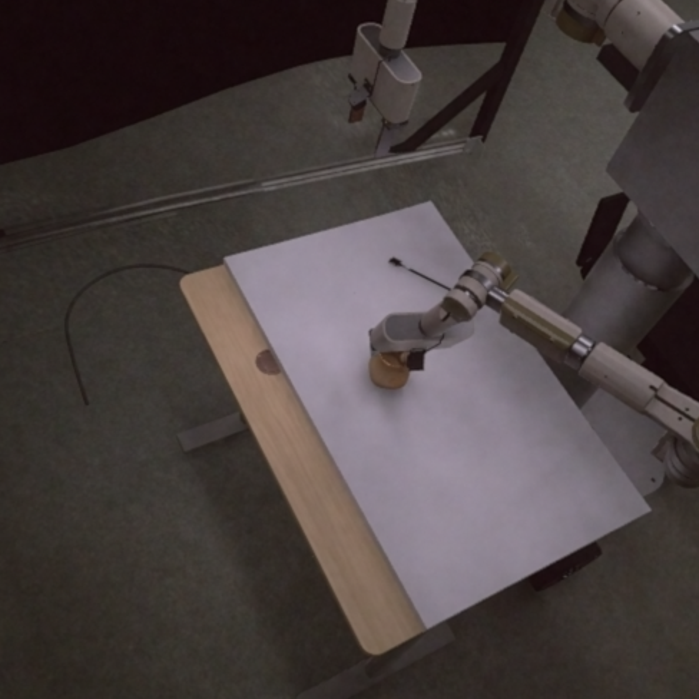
Find the real distance, not the image one, between the surface at (678, 153) and the surface at (659, 89).
A. 10cm B. 21cm
-> A
Find the real distance, not the image one, between the surface at (156, 340) and the surface at (166, 483).
A. 10cm B. 21cm C. 45cm
-> C
Find the real distance, not the image one, between the surface at (556, 410) and the surface at (679, 333).
A. 33cm B. 72cm C. 49cm D. 106cm
-> B
Looking from the camera, how much further away is the surface at (156, 340) than the surface at (659, 89)?
A. 104cm B. 48cm
-> A
The surface at (678, 153) or the surface at (556, 410), which one's closer?
A. the surface at (678, 153) B. the surface at (556, 410)
-> A
Please report the distance between the lens and the surface at (679, 333).
A. 59cm B. 205cm C. 384cm D. 110cm
-> B
What's the camera's distance to the surface at (148, 360)?
A. 106cm B. 221cm
-> B
Can you tell how far the surface at (166, 483) is from the camera?
A. 127cm B. 321cm C. 511cm D. 202cm
-> D
